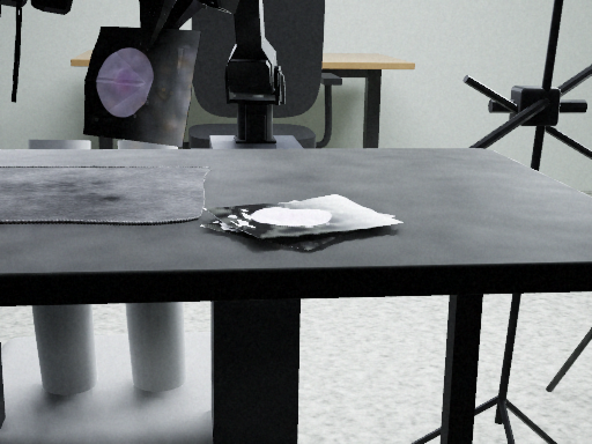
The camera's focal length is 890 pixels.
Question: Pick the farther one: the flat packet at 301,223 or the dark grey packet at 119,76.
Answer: dark grey packet

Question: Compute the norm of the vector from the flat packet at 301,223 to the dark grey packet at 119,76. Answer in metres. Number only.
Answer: 0.30

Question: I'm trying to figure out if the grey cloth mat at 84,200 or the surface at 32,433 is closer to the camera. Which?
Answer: grey cloth mat at 84,200

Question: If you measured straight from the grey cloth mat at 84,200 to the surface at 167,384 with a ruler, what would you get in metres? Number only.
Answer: 0.78

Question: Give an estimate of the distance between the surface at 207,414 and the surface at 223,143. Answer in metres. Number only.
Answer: 0.50

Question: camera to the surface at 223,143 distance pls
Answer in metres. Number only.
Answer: 1.40

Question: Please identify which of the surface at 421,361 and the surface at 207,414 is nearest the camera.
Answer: surface at 207,414

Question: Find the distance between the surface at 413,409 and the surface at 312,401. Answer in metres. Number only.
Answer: 0.25

